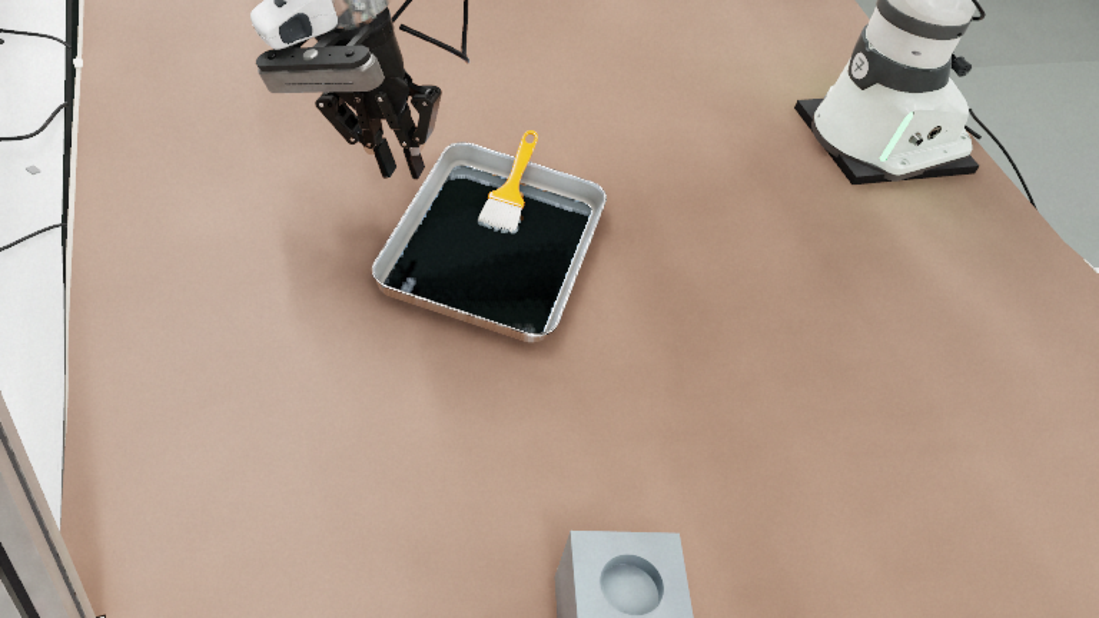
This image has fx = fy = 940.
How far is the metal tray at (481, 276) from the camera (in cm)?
105.2
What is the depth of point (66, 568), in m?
0.587
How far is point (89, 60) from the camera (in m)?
1.178
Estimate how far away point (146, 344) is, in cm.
89.9
